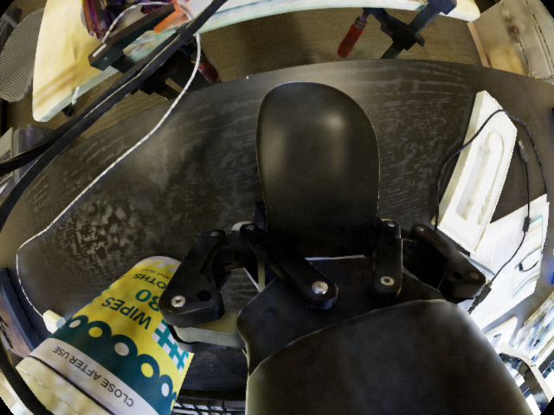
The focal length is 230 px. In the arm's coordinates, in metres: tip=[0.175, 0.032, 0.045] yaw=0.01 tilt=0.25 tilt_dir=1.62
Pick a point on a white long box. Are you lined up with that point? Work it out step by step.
White long box: pixel (472, 192)
Where the gripper would land: (300, 199)
Gap right in the image ≈ 0.232 m
Gap up in the image ≈ 0.011 m
Image right, in the arm's axes = (cos(yaw), sin(yaw)) = (cos(0.01), sin(0.01)) = (1.000, 0.010)
Image up, in the arm's axes = (-sin(yaw), cos(yaw)) = (-0.010, 1.000)
Move = gap right * image right + gap up * image up = 0.232 * (1.000, 0.010) + 0.011 * (-0.010, 1.000) = (0.232, 0.013) m
Goal = tip + move = (0.175, 0.032) + (0.232, 0.013) = (0.407, 0.045) m
Distance to move = sqrt(0.232^2 + 0.013^2) = 0.232 m
Lined up (within 0.02 m)? 0.232 >= 0.02, so no
